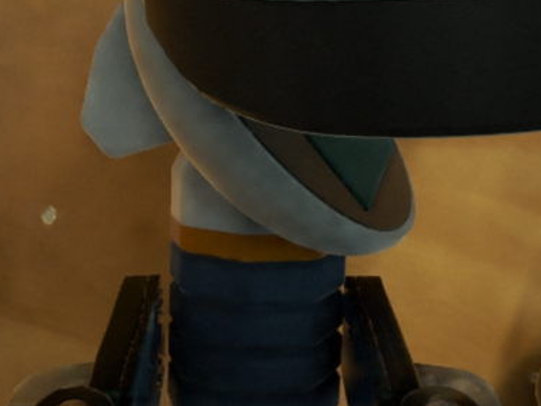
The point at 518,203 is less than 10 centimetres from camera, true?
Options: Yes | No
No
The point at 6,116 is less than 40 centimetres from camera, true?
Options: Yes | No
Yes
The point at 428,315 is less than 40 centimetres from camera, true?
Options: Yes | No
Yes
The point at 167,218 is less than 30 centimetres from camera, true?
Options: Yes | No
Yes
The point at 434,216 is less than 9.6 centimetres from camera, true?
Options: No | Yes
No
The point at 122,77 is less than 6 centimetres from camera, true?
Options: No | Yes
No
